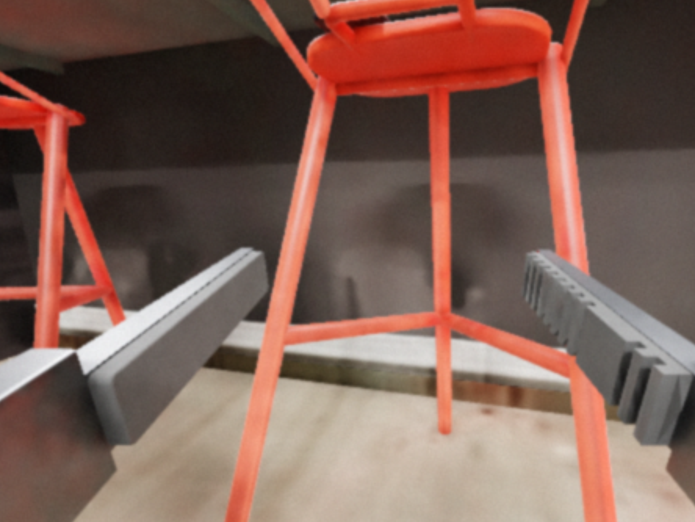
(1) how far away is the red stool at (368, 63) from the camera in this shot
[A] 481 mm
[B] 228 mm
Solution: A
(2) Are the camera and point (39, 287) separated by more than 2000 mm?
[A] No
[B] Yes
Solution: A
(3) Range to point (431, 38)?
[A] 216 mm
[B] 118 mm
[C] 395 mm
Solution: C
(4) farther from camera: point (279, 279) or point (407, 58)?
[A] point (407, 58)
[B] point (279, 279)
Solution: B
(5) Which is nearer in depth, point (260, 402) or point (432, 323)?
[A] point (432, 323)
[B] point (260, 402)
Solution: B
